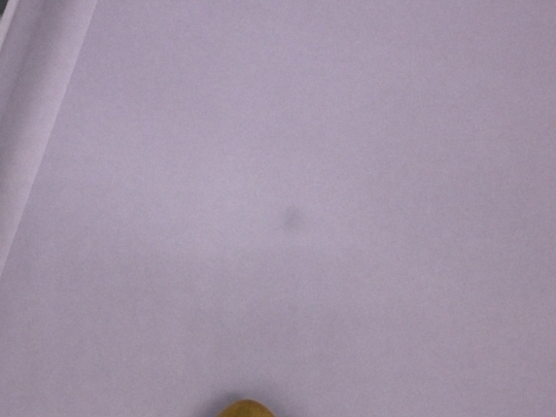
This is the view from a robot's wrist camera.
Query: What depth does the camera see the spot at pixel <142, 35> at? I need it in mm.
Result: 165 mm
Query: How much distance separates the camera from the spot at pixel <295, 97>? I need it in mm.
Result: 162 mm
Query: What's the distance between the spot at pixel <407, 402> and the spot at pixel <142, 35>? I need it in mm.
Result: 93 mm
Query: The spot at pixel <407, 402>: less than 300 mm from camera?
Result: Yes
